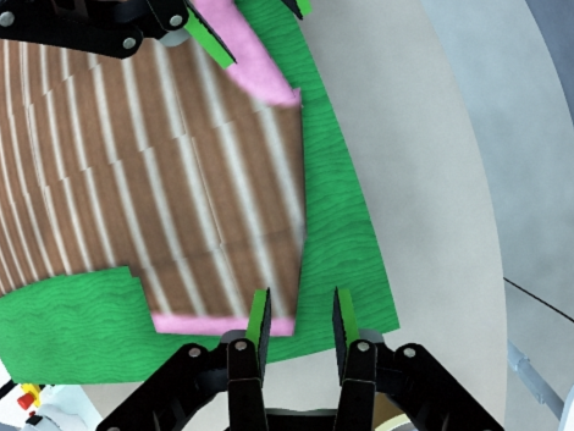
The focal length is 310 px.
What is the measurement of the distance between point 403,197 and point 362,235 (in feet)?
0.37

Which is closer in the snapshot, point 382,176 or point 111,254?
point 111,254

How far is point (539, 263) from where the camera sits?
112.5 centimetres

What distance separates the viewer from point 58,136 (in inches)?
7.48

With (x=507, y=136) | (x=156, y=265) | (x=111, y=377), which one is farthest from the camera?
(x=507, y=136)

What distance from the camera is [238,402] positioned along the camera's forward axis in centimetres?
8.8

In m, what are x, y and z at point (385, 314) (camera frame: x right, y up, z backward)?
(0.064, -0.064, -0.191)

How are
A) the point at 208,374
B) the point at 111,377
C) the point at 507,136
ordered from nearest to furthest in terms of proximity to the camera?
the point at 208,374
the point at 111,377
the point at 507,136

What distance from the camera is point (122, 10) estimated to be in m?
0.09

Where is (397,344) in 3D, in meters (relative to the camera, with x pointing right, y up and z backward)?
(0.118, -0.137, -0.300)

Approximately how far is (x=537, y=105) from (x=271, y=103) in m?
1.46

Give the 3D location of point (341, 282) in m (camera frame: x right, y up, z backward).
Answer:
(0.034, -0.042, -0.190)

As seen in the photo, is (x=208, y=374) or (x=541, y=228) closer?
(x=208, y=374)

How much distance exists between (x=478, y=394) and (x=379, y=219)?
0.905ft

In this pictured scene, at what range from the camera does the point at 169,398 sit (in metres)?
0.10

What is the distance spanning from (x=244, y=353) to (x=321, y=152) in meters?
0.12

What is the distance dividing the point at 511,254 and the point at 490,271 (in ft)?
3.82

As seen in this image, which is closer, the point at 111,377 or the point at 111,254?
the point at 111,254

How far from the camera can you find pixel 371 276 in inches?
7.38

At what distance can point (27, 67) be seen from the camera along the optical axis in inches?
7.23

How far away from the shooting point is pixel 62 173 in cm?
19.5

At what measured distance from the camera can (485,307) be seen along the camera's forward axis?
283 mm

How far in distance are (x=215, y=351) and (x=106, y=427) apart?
5.7 cm
